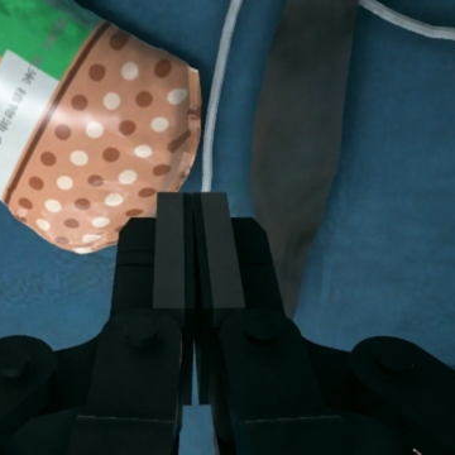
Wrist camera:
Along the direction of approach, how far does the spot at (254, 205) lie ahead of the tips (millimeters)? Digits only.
181
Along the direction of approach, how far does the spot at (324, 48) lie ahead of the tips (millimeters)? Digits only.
172
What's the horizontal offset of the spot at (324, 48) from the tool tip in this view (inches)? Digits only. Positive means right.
+2.4
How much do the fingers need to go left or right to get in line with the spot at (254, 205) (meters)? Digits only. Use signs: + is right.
+0.039
